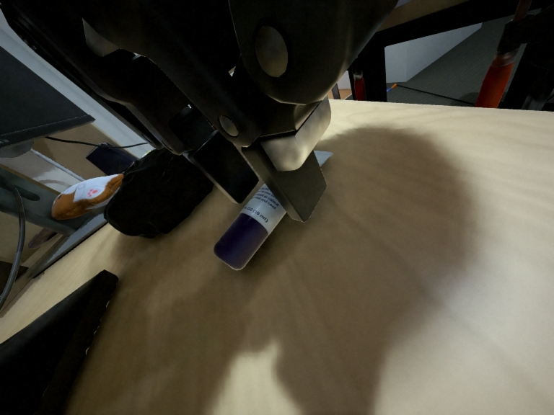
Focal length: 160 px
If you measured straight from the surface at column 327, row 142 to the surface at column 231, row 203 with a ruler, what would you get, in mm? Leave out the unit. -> 82
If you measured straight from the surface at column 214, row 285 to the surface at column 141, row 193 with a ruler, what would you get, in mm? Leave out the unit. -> 109
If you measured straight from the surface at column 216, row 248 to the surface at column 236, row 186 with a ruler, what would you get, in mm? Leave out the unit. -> 39
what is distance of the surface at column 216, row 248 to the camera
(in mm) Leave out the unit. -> 67
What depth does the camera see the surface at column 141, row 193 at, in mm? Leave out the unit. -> 134
